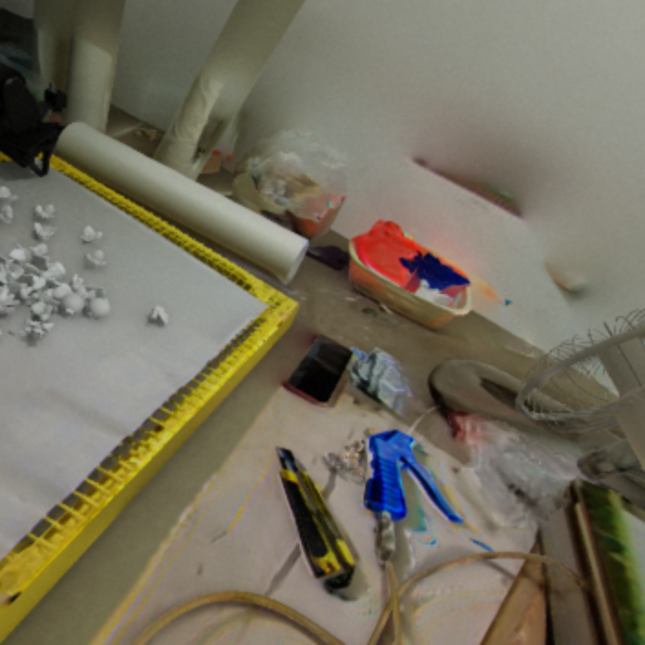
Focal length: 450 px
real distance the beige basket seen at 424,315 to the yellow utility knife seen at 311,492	51.9 centimetres
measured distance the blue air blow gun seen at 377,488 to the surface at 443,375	31.6 centimetres
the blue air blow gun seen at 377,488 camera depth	62.0 centimetres
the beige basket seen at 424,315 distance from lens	98.4 centimetres
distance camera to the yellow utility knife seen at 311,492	58.7 centimetres
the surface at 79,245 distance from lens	72.1 centimetres
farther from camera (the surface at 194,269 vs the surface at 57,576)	the surface at 194,269
